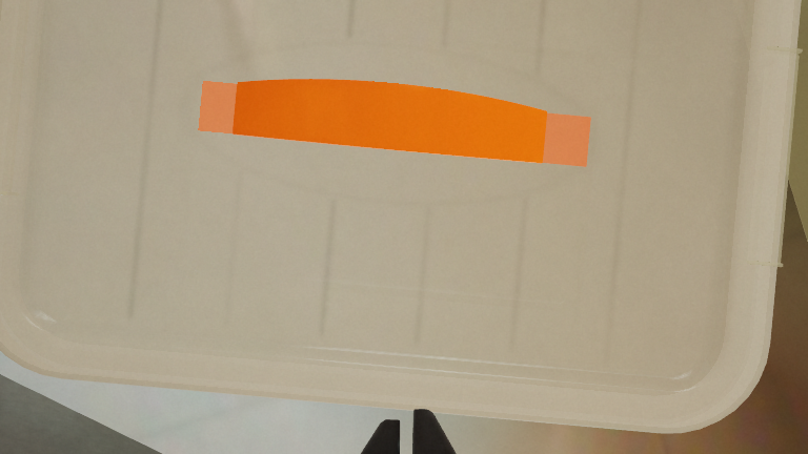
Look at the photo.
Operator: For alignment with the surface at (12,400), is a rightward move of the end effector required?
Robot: Nope.
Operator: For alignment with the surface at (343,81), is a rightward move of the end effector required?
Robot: Nope.
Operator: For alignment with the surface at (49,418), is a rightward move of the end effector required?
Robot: Nope.
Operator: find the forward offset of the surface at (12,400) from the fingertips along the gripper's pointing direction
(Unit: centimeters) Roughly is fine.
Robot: The surface at (12,400): 19 centimeters.
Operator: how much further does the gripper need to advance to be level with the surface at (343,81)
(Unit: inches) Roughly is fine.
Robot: Roughly 6 inches.
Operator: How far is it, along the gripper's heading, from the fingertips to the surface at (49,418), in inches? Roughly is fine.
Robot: 7 inches or so.
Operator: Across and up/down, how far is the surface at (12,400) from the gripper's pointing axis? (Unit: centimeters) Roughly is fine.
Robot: Move the gripper 23 centimeters left and 15 centimeters down.
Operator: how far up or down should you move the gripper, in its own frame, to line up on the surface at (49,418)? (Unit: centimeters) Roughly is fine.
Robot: Move the gripper 16 centimeters down.
